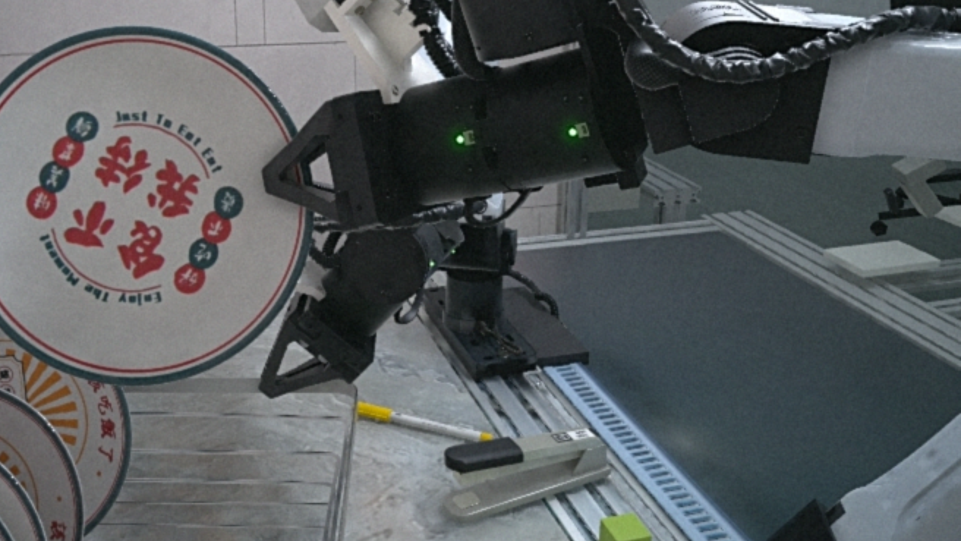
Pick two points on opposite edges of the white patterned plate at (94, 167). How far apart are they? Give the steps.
Physical size: about 20.1 cm
Opposite edges: (95, 29), (165, 383)
Size in the image = sqrt((165 - 95)^2 + (383 - 29)^2) = 361 px
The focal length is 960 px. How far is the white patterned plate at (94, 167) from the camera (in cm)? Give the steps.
Depth = focal length * physical size / size in the image = 960 * 20.1 / 361 = 53.5 cm
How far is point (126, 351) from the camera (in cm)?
54.7
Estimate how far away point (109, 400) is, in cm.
71.6
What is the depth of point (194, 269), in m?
0.56
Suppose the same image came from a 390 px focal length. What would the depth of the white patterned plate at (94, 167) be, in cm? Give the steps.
Depth = focal length * physical size / size in the image = 390 * 20.1 / 361 = 21.7 cm
